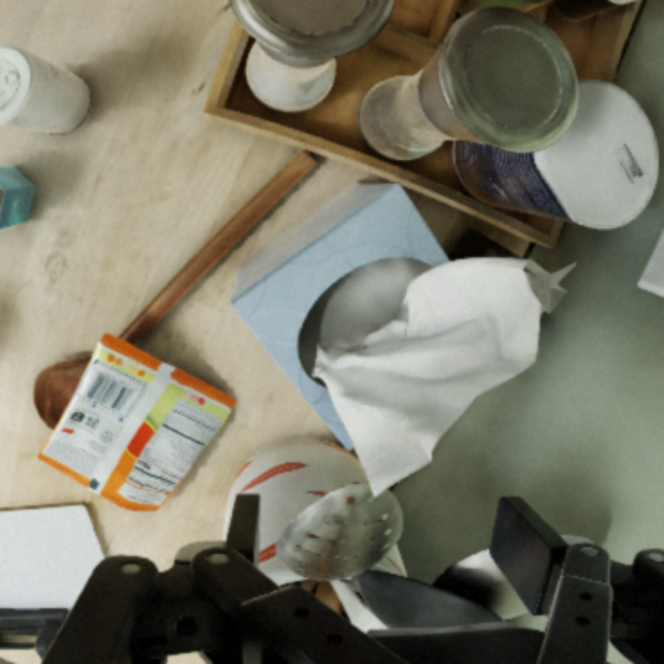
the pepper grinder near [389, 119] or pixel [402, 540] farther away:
pixel [402, 540]
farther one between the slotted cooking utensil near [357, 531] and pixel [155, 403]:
pixel [155, 403]
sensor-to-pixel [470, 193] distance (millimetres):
398
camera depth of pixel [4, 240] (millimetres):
370
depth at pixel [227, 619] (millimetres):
100
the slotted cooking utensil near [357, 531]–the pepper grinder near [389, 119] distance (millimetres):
247
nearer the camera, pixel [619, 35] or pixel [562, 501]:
pixel [562, 501]
